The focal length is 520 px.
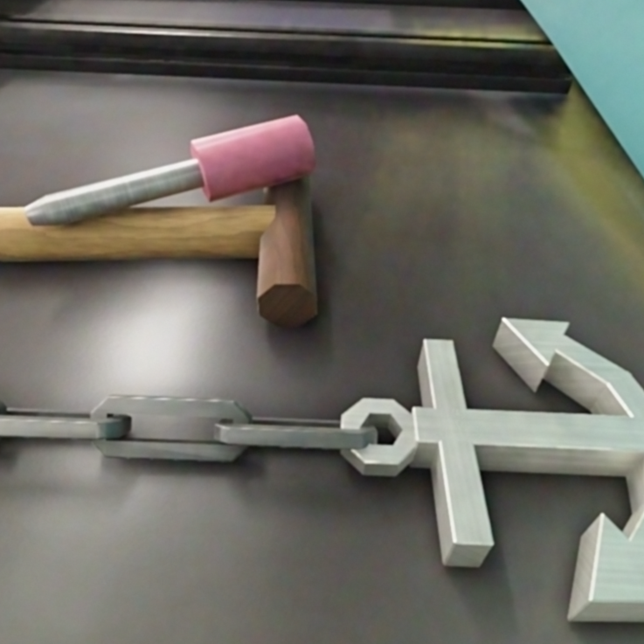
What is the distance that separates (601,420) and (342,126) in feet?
0.54

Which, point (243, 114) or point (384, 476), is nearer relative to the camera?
point (384, 476)

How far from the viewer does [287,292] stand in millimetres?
125

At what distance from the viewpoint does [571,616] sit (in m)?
0.08

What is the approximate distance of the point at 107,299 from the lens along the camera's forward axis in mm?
140

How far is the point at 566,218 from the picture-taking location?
6.81 inches

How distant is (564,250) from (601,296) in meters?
0.02

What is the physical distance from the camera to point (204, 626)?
8.4 cm

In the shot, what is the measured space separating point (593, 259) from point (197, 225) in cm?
11.7

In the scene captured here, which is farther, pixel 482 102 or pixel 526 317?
pixel 482 102

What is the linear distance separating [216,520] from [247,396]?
0.03 m

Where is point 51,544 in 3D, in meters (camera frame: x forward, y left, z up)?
(0.093, 0.048, -0.040)

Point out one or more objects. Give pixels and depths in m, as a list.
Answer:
- pink-handled rod [256, 155]: 0.143 m

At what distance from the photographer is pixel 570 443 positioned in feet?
0.32

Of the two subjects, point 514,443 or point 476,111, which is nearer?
point 514,443

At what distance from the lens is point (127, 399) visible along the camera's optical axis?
10.3 cm

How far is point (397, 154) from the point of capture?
0.20 metres

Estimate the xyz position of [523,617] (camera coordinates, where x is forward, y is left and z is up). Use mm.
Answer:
(86, -33, -49)
